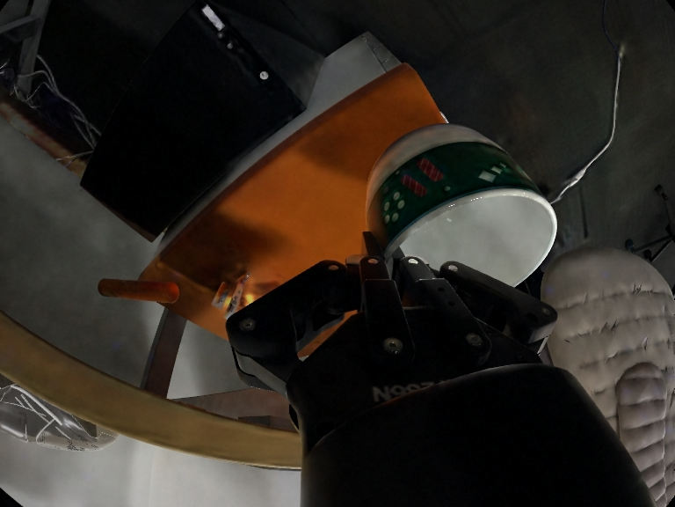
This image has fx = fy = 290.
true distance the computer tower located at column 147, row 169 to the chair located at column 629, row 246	216 cm.
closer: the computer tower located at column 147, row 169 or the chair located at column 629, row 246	The computer tower.
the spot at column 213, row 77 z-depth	30 cm.
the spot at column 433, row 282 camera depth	10 cm.
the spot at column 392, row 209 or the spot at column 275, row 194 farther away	The spot at column 275, row 194.
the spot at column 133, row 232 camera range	87 cm.
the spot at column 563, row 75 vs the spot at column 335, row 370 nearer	The spot at column 335, row 370.
